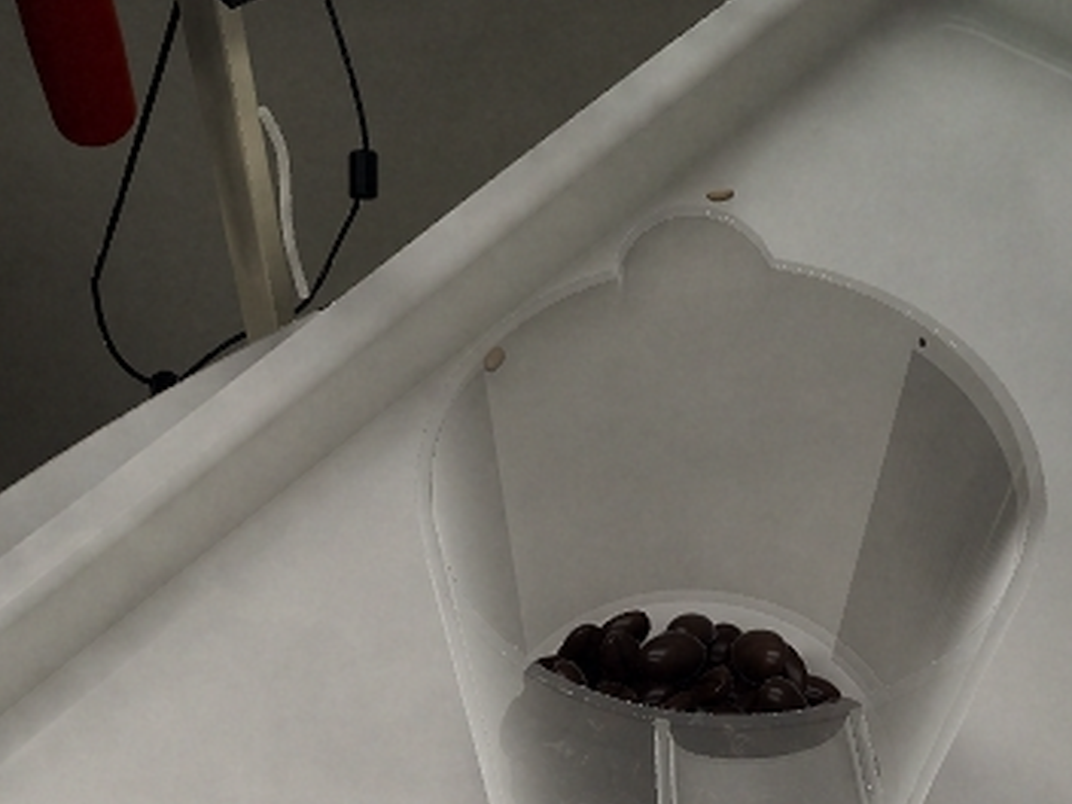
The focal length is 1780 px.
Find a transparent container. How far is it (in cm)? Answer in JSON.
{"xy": [893, 561], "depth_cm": 27.9}
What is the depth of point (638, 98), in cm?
37.8
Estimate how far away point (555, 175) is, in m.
0.37
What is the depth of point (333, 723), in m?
0.32
